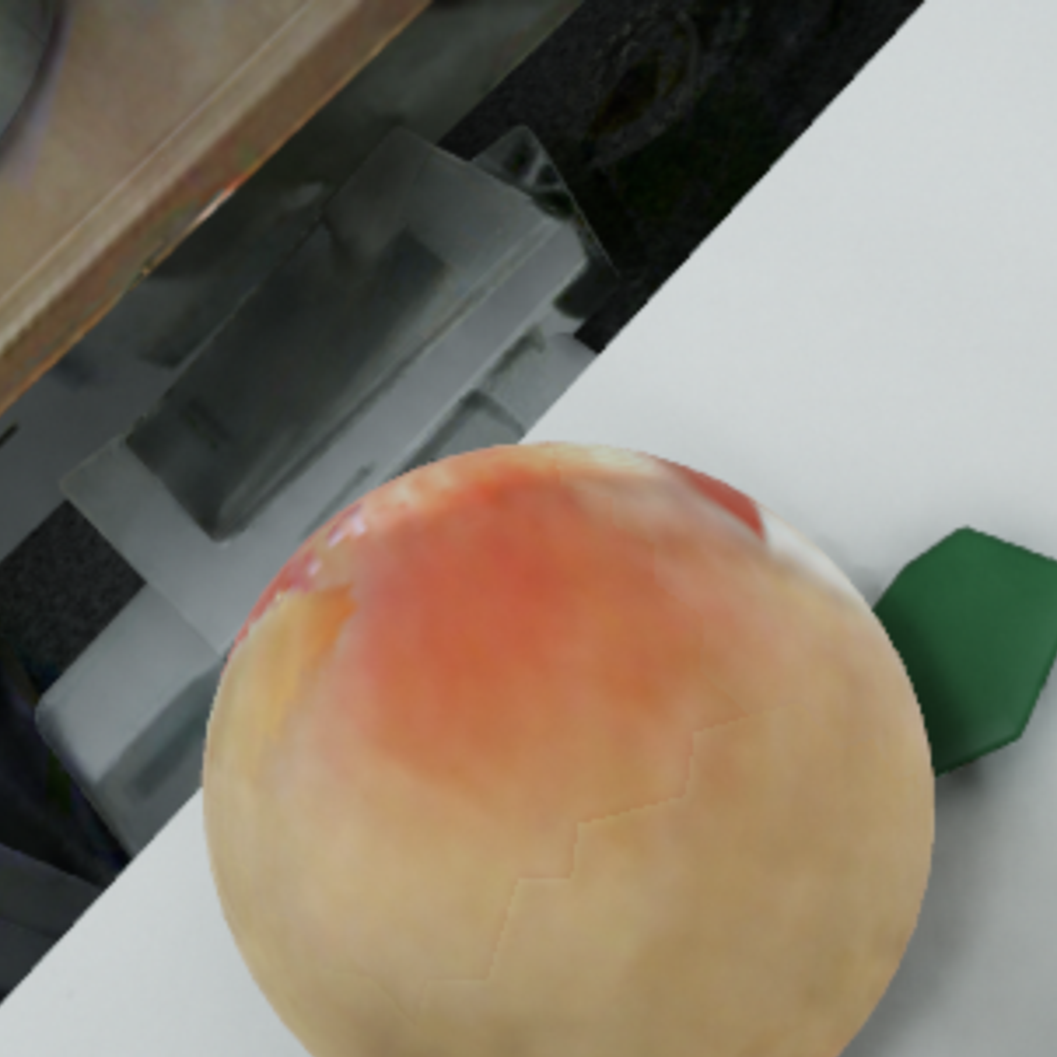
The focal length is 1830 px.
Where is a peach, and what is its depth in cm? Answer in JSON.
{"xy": [575, 817], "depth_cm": 15.1}
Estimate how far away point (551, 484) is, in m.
0.17
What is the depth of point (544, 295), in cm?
105.1
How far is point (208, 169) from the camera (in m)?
0.45
